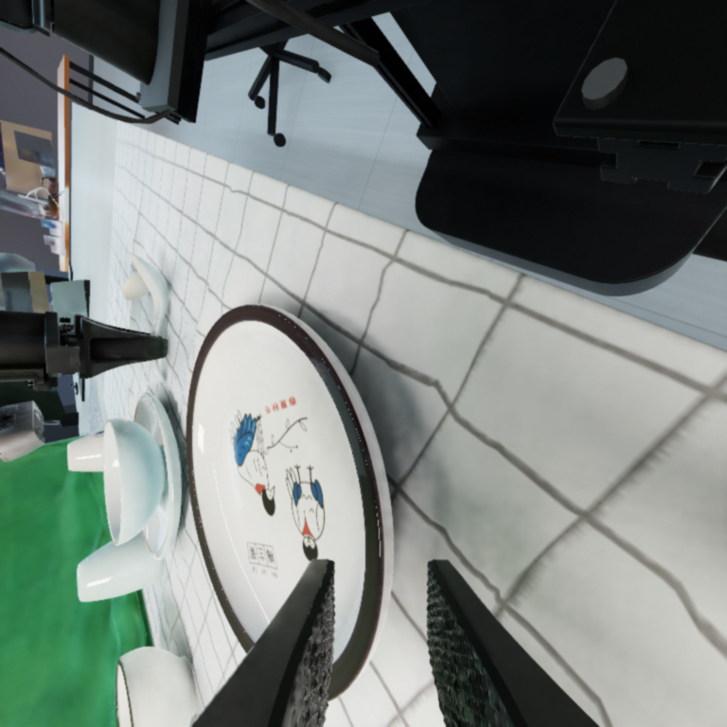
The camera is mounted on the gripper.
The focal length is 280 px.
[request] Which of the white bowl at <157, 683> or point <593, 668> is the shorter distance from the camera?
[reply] Point <593, 668>, I think.
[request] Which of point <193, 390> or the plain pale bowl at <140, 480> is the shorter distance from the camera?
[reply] Point <193, 390>, I think.
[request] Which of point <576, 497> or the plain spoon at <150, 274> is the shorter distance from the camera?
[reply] Point <576, 497>, I think.
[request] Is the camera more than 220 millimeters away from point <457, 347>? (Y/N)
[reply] N
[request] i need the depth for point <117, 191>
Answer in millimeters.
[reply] It's about 531 millimeters away.
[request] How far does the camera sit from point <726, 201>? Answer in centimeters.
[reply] It's 40.0 centimeters away.
